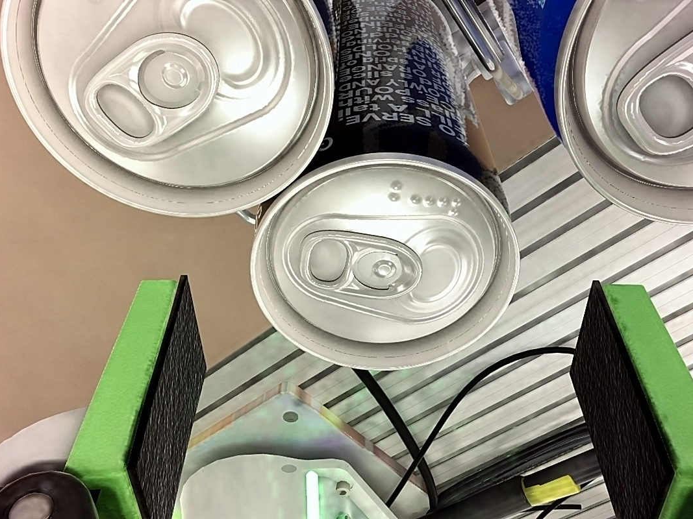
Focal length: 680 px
pixel (638, 375) depth from viewpoint (mm): 93
camera range to pixel (310, 471) (mm): 548
closer to camera (pixel (276, 448) vs pixel (273, 38)): pixel (273, 38)
pixel (393, 262) camera range (mm): 131
d(pixel (451, 399), pixel (273, 38)) (mm): 475
depth to pixel (451, 399) (mm): 548
estimated 3D distance, pixel (310, 471) to pixel (276, 448) (mm): 38
